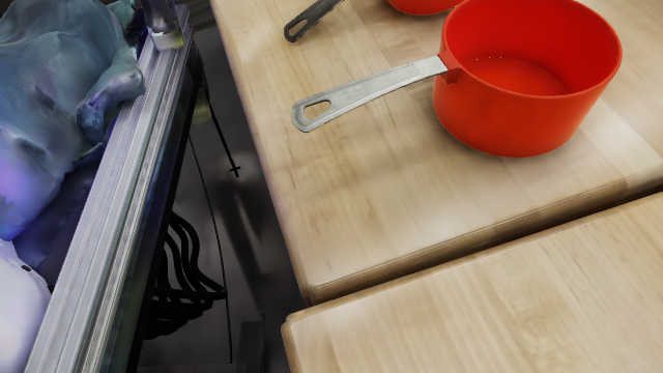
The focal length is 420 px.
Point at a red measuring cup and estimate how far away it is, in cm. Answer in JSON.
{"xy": [487, 47], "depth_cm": 27.1}
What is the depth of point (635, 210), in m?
0.212
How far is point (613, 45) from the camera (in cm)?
21.4
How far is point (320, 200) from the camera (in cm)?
22.6
